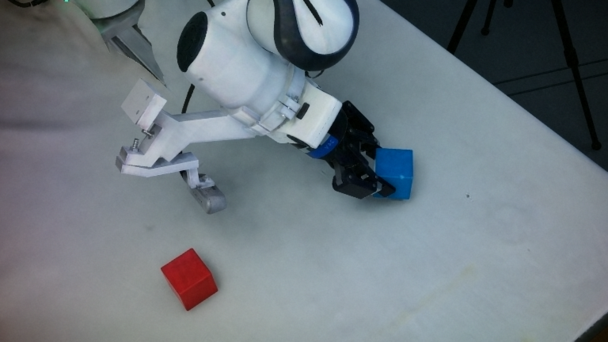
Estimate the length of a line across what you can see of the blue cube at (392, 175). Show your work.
Physical size ≈ 6.8 cm
Edge pixels: (392, 198), (394, 148)
Size in the image = √((394 - 392)² + (198 - 148)²) = 50 px
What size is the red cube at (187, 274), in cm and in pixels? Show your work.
Physical size ≈ 6.8 cm
Edge pixels: (176, 258), (204, 300)
Size in the image = √((204 - 176)² + (300 - 258)²) = 50 px
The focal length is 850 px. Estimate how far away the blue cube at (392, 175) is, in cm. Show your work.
Distance from the camera = focal length × physical size / size in the image = 850 × 6.8 / 50 = 115.6 cm
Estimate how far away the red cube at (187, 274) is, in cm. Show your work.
Distance from the camera = focal length × physical size / size in the image = 850 × 6.8 / 50 = 115.6 cm
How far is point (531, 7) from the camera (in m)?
2.392
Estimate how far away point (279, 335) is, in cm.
107.9
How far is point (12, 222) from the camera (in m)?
1.222
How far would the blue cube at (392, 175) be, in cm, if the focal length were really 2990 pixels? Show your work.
Distance from the camera = focal length × physical size / size in the image = 2990 × 6.8 / 50 = 406.6 cm
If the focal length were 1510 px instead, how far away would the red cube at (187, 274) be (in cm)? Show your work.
Distance from the camera = focal length × physical size / size in the image = 1510 × 6.8 / 50 = 205.4 cm
